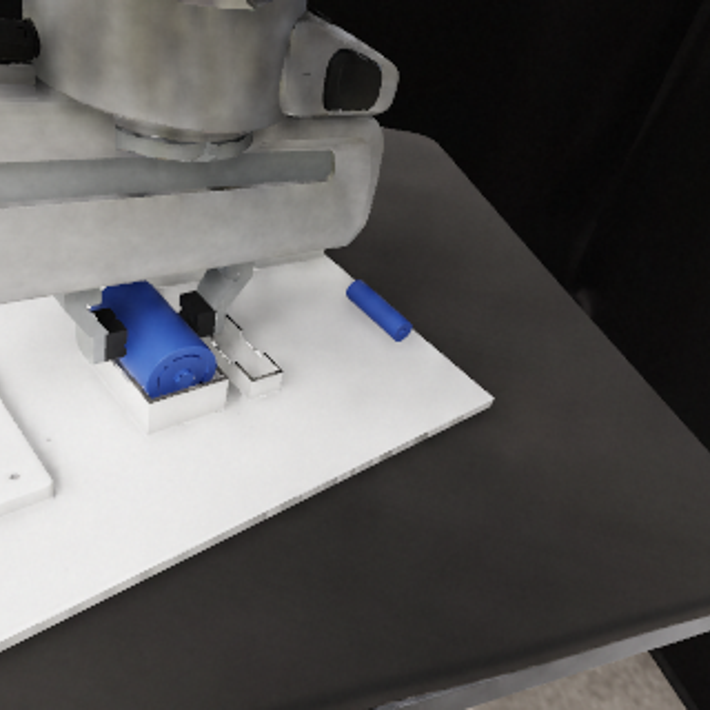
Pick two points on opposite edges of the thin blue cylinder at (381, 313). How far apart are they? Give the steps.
Physical size ≈ 5.2 cm
Opposite edges: (350, 284), (408, 337)
Apparent size = √((408 - 350)² + (337 - 284)²) = 79 px
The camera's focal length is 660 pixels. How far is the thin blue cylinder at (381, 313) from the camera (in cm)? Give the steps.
Depth = focal length × physical size / apparent size = 660 × 5.2 / 79 = 43.4 cm
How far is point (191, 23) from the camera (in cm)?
19.6
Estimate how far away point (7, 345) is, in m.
0.314
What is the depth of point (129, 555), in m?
0.250
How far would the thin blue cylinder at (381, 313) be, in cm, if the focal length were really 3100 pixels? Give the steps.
Depth = focal length × physical size / apparent size = 3100 × 5.2 / 79 = 204.1 cm
